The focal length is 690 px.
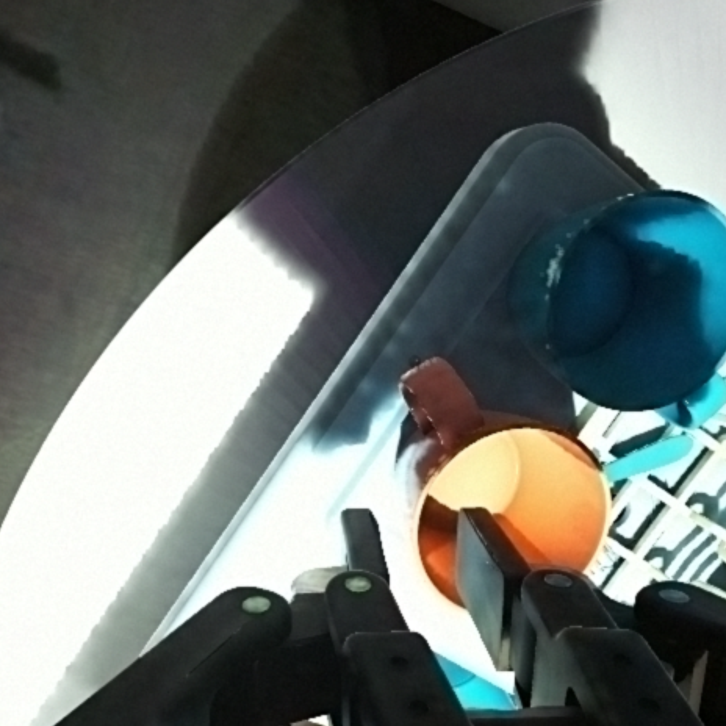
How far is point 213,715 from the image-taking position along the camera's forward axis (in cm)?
11.2

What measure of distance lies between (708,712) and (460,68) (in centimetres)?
26.6

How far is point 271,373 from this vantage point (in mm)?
314

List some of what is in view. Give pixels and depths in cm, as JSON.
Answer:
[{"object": "blue cup", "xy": [609, 316], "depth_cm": 22.8}]

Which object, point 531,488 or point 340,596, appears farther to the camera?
point 531,488

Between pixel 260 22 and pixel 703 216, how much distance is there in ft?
4.066

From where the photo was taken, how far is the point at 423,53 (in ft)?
4.369

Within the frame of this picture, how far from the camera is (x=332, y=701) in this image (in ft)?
0.385

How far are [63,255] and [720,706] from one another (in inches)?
51.49

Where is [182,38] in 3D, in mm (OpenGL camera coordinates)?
(-324, 575, -1228)

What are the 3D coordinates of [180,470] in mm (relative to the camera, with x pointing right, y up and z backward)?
(-86, -50, -312)

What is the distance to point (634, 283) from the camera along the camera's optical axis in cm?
22.7

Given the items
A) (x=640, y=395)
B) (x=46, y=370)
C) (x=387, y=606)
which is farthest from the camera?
(x=46, y=370)

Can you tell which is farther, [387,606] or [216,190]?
[216,190]

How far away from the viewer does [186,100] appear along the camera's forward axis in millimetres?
1248

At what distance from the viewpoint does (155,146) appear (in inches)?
49.16

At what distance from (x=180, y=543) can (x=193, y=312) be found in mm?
111

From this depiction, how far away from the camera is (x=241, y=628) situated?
0.353ft
